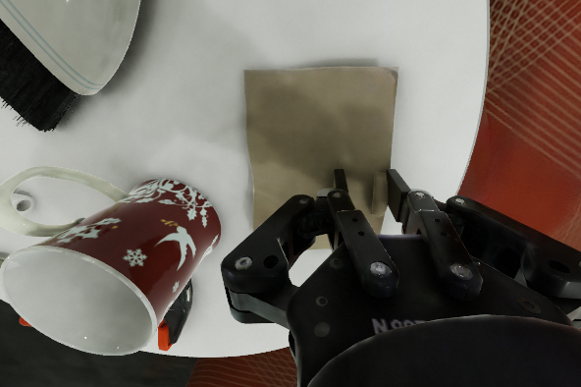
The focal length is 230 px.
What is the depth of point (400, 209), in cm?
13.7
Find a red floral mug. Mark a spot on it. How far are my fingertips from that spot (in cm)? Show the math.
Where the fingertips would meet: at (363, 180), depth ≈ 17.1 cm
Red floral mug: at (102, 304), depth ≈ 17.5 cm
Forward = object depth − fingertip depth = 17.5 − 17.1 = 0.4 cm
Right of the fingertips ≈ -19.9 cm
Down from the fingertips ≈ 9.5 cm
Distance = √(forward² + right² + down²) = √(0.4² + (-19.9)² + 9.5²) = 22.1 cm
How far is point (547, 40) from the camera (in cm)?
37.0
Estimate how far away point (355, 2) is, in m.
0.146
